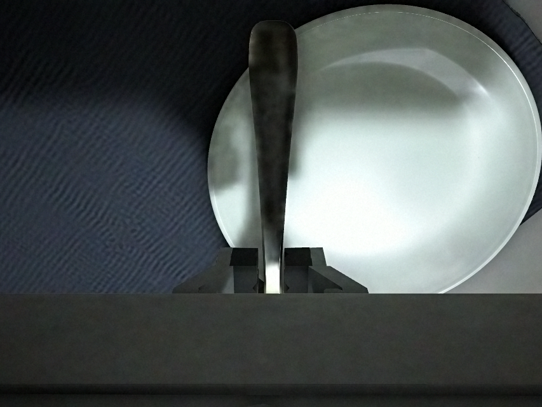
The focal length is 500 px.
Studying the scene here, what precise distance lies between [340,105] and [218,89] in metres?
0.051

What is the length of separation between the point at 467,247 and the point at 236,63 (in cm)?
13.2

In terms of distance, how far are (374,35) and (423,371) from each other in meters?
0.127

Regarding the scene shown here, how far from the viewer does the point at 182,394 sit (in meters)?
0.106

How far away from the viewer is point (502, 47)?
0.198 m

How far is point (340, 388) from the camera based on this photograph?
0.347ft

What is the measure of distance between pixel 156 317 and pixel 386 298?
6.1 cm

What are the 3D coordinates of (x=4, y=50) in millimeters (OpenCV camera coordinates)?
(-106, -61, 200)

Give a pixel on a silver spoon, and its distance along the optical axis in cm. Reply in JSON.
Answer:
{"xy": [274, 51], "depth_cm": 15.8}

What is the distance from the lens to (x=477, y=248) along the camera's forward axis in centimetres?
22.8

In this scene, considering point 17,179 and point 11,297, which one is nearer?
point 11,297

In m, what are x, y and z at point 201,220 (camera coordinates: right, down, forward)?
(-0.033, 0.008, 0.235)

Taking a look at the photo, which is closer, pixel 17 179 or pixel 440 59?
pixel 440 59

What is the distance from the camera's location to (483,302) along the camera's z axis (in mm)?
133

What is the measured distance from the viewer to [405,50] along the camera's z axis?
7.52 inches

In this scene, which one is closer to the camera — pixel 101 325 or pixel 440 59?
pixel 101 325

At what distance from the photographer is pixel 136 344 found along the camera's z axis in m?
0.118

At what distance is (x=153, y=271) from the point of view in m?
0.249
